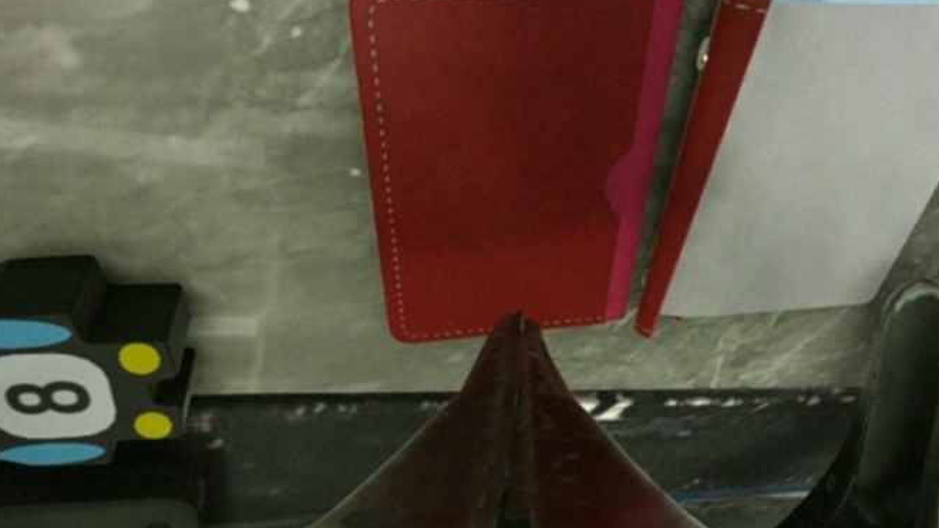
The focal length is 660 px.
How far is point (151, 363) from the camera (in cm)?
15.1
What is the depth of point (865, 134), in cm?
16.3
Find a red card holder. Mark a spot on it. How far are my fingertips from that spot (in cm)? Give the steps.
Where the fingertips would meet: pixel (511, 303), depth: about 13.5 cm
Red card holder: pixel (478, 106), depth: about 14.5 cm
Forward = object depth - fingertip depth = 14.5 - 13.5 = 1.0 cm
Right of the fingertips: about -0.7 cm
Down from the fingertips: about -4.1 cm
Total distance = sqrt(forward^2 + right^2 + down^2) = sqrt(1.0^2 + (-0.7)^2 + (-4.1)^2) = 4.3 cm
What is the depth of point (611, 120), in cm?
15.3
